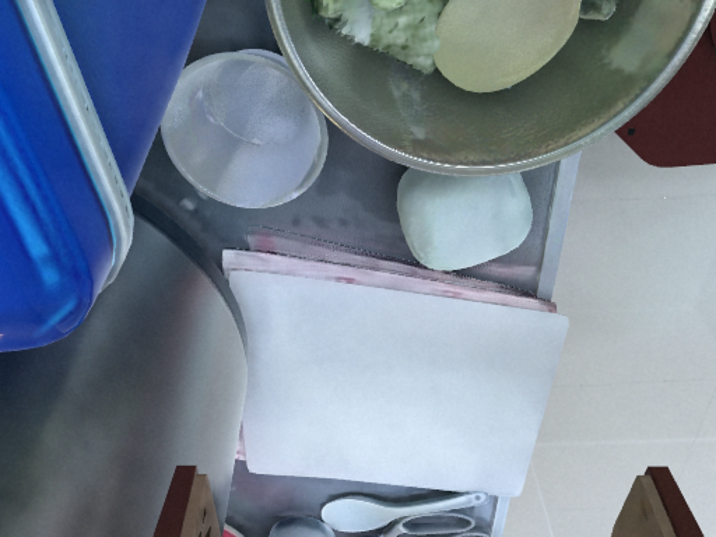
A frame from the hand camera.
Input: What's the approach distance from the fingertips to the spot at pixel x=151, y=376?
A) 9 cm
B) 19 cm
Output: B)
Input: In which lateral direction, left or right, does the spot at pixel x=151, y=376 sit relative to the gripper?
A) left
B) right
Output: A)
Input: can u tell if the spot at pixel x=2, y=444 is left or right of gripper
A) right
B) left
Output: B)
Input: Along the line the hand is pointing, how far ahead of the fingertips does the lumpy green food seen at x=399, y=32 lie?
A) 49 cm
B) 30 cm
Output: B)
Input: What forward distance along the approach axis separates the fingertips from the spot at pixel x=225, y=347?
A) 14 cm
B) 27 cm
Output: B)
Input: what sideways move puts the gripper in line with the spot at pixel x=225, y=347?
A) left 11 cm
B) right 11 cm
Output: A)
